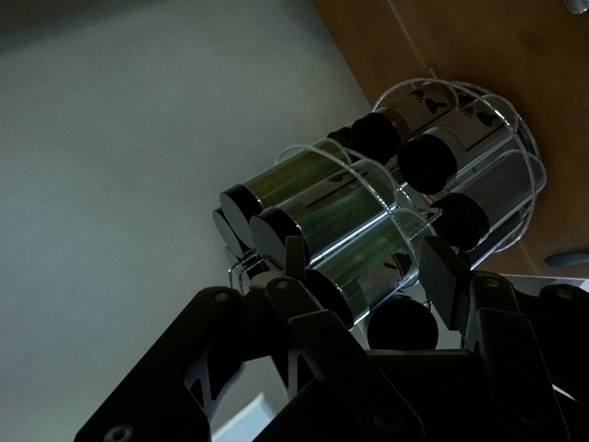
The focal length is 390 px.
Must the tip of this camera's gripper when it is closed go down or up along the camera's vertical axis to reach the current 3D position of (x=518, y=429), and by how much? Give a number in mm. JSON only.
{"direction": "down", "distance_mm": 21}

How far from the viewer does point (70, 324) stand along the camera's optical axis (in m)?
0.34

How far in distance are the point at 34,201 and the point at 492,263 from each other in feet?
1.53

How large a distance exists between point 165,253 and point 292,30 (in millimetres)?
281

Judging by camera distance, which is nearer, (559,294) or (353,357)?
(353,357)

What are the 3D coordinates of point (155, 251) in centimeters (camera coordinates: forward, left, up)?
(36.7, 13.1, -2.9)

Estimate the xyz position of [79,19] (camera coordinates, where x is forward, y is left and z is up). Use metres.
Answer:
(0.361, 0.199, 0.185)

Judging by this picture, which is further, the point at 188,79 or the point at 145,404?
the point at 188,79

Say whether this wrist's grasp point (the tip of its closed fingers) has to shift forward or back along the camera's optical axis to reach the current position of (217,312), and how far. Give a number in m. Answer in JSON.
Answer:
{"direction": "back", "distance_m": 0.063}

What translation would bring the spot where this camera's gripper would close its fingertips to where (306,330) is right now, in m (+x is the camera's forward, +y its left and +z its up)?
(-0.077, 0.026, -0.012)

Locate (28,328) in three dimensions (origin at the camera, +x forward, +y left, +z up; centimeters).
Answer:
(32.6, 22.2, -8.9)

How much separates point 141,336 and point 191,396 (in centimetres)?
30.9

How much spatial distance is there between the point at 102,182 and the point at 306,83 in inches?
9.35

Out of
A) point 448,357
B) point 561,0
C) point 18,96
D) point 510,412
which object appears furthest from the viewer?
point 18,96

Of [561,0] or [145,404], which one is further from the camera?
[561,0]

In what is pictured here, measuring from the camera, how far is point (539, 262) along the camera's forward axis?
389 mm

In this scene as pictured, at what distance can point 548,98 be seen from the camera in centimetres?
29.6

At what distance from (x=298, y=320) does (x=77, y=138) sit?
0.34 meters

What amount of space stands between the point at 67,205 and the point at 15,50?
0.463 feet

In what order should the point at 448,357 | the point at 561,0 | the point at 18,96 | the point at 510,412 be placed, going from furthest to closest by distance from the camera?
1. the point at 18,96
2. the point at 561,0
3. the point at 448,357
4. the point at 510,412

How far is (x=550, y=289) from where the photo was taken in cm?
11.7

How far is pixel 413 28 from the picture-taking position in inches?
14.14

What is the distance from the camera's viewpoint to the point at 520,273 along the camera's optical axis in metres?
0.42

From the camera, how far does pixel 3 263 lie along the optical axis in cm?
32.4

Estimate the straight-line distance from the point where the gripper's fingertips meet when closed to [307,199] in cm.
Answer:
7.3

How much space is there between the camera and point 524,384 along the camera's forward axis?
0.08 meters

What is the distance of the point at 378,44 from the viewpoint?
1.328ft
